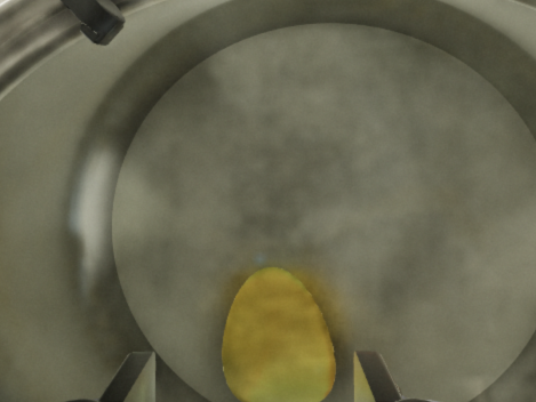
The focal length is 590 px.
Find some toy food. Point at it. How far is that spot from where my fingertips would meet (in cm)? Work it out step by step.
Where the fingertips would meet: pixel (255, 380), depth: about 16.6 cm
Toy food: pixel (264, 336), depth: about 18.2 cm
Forward = object depth - fingertip depth = 18.2 - 16.6 = 1.6 cm
Right of the fingertips: about 0.2 cm
Down from the fingertips: about -0.7 cm
Distance = sqrt(forward^2 + right^2 + down^2) = sqrt(1.6^2 + 0.2^2 + (-0.7)^2) = 1.8 cm
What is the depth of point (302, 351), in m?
0.18
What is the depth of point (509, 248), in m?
0.18
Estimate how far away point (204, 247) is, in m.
0.19
